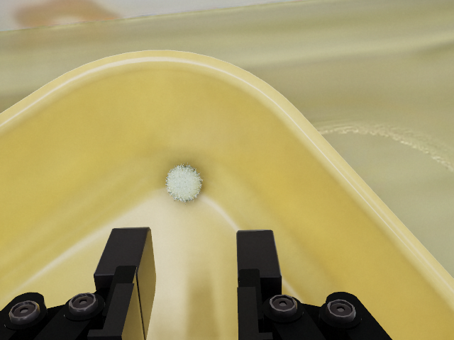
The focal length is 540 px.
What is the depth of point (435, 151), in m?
0.219
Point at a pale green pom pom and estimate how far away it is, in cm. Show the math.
Pixel: (178, 182)
Opposite edges: (183, 164), (183, 200)
Size in the image = 200 − 164 = 36 px
Actual size ≈ 1.4 cm
Distance from the camera = focal length × actual size ÷ size in the image = 540 × 1.4 ÷ 36 = 21.0 cm
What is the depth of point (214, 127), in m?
0.183
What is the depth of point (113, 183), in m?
0.206
